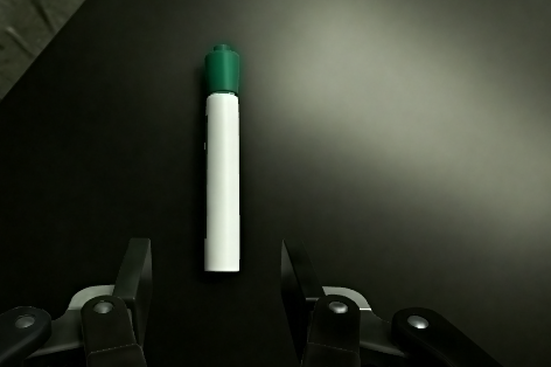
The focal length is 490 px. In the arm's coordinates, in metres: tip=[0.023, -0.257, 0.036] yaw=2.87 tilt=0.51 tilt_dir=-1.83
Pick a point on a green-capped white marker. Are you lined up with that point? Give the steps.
Green-capped white marker: at (223, 196)
Where the gripper would land: (214, 260)
Error right in the picture ≈ 0.005 m
Error up in the picture ≈ 0.030 m
Picture right, in the arm's axes = (cos(yaw), sin(yaw)) = (cos(2.87), sin(2.87)) = (-0.963, 0.268)
Picture up, in the arm's axes = (-sin(yaw), cos(yaw)) = (-0.268, -0.963)
Move = error right * picture right + error up * picture up = 0.005 * (-0.963, 0.268) + 0.030 * (-0.268, -0.963) = (-0.013, -0.028) m
Goal = tip + move = (0.023, -0.257) + (-0.013, -0.028) = (0.010, -0.285) m
Length of the move = sqrt((-0.013)^2 + (-0.028)^2) = 0.031 m
Lined up (within 0.02 m)? 0.031 >= 0.02, so no
